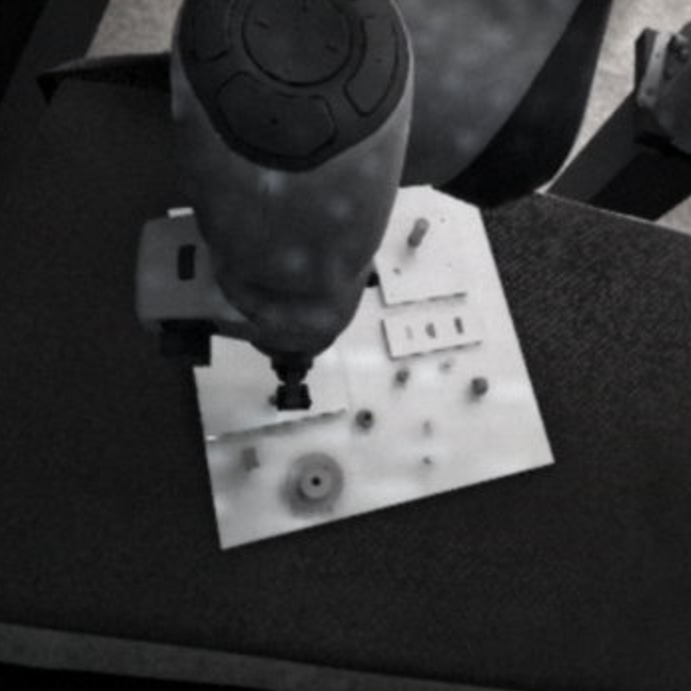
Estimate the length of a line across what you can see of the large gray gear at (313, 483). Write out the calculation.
True size ≈ 5.9 cm
Opposite edges: (296, 505), (333, 459)
Size in pixels = √((333 - 296)² + (505 - 459)²) = 59 px
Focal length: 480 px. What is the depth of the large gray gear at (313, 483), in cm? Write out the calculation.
Depth = focal length × true size / size in pixels = 480 × 5.9 / 59 = 48.0 cm
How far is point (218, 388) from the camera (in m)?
0.503
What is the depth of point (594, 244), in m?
0.671
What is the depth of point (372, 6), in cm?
14.7
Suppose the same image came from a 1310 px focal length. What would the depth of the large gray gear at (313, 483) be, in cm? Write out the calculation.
Depth = focal length × true size / size in pixels = 1310 × 5.9 / 59 = 131.0 cm
